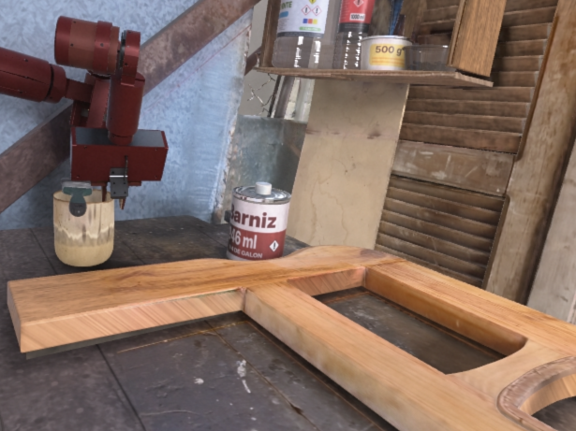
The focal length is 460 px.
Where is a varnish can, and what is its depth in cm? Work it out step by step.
Pixel: (254, 235)
Edge pixels: (229, 221), (286, 227)
Apparent span = √((286 − 229)² + (227 − 221)²) = 57 px
Physical span ≈ 10.4 cm
Distance = focal length × physical span / apparent span = 460 × 10.4 / 57 = 83.9 cm
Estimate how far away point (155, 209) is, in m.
1.143
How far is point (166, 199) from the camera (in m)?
1.154
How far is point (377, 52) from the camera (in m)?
0.877
